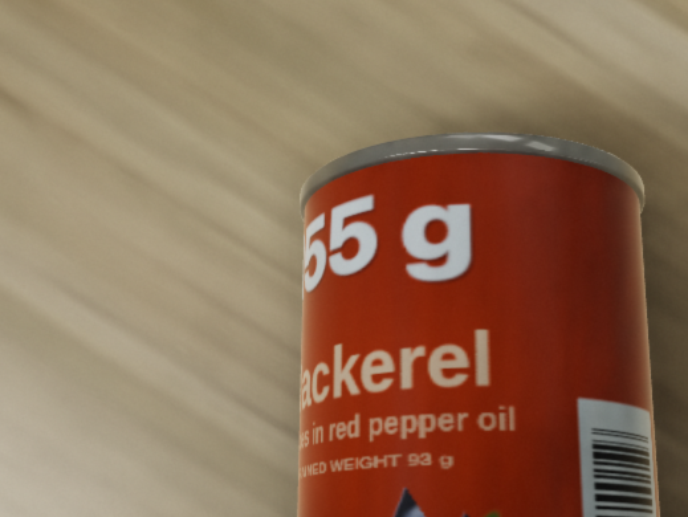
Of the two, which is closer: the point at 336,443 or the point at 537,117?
the point at 336,443

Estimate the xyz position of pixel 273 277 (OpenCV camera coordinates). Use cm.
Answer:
(-1.3, 0.4, 19.4)

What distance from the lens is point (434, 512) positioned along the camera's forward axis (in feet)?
0.42

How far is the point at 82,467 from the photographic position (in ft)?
0.64

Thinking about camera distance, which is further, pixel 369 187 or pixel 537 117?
pixel 537 117

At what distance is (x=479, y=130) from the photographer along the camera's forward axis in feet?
0.63

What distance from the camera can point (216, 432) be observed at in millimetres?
194

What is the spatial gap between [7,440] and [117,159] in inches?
2.16

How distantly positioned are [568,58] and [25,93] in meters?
0.10

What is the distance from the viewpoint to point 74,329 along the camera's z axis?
0.643 feet

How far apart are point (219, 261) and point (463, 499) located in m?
0.08

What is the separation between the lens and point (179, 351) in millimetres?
195

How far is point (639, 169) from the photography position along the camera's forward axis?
0.19 meters

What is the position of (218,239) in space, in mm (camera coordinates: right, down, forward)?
(-23, -3, 195)

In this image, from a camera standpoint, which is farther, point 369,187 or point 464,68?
point 464,68

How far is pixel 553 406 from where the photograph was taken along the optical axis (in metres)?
0.13

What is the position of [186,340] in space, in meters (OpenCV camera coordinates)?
(-0.029, 0.015, 0.195)

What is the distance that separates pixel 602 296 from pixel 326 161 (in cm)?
6.9

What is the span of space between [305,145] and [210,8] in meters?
0.03

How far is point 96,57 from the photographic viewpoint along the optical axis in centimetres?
19.7

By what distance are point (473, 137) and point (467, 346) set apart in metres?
0.03
